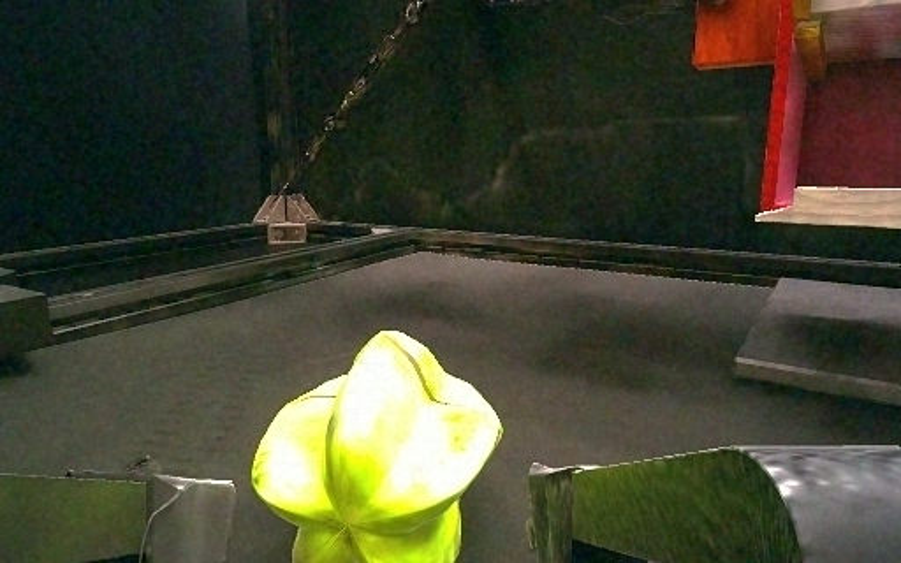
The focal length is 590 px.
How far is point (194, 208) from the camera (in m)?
0.558
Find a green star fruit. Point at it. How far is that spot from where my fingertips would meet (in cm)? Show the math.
Where the fingertips would meet: at (381, 498), depth ≈ 11.4 cm
Green star fruit: at (321, 461), depth ≈ 10.7 cm
Ahead = object depth − fingertip depth = 10.7 − 11.4 = -0.7 cm
Right of the fingertips ≈ -1.0 cm
Down from the fingertips ≈ -0.9 cm
Total distance = √(ahead² + right² + down²) = √((-0.7)² + (-1.0)² + (-0.9)²) = 1.5 cm
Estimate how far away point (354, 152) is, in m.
0.576
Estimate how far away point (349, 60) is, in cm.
55.9
